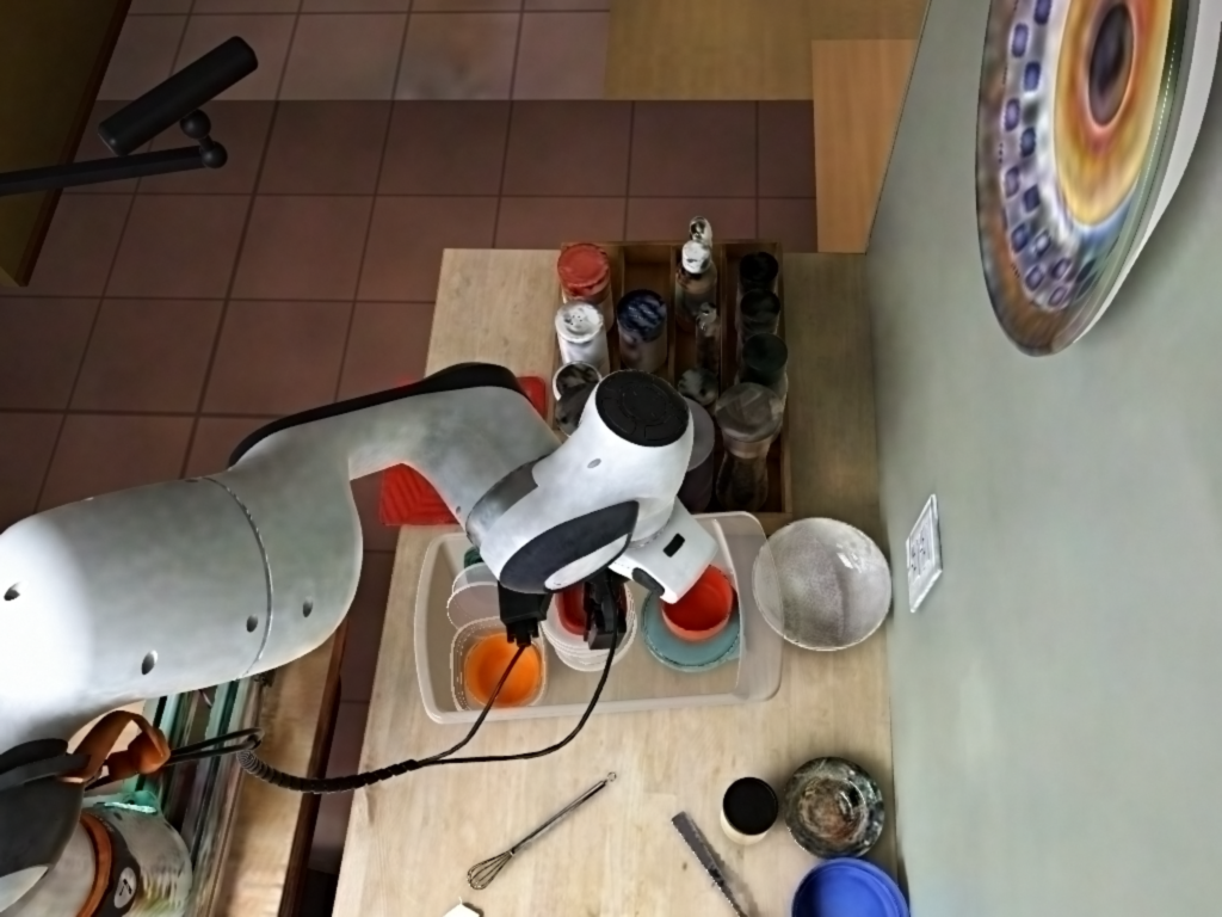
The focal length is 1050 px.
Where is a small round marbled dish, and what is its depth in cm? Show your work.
Location: (824, 787)
Endpoints: (782, 808), (884, 808)
Apparent size = 884 - 782 = 102 px
True size: about 9.6 cm
Distance from the camera = focal length * true size / apparent size = 1050 * 9.6 / 102 = 98.8 cm
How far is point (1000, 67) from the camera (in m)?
0.616
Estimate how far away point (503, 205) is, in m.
2.512
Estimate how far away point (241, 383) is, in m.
2.343
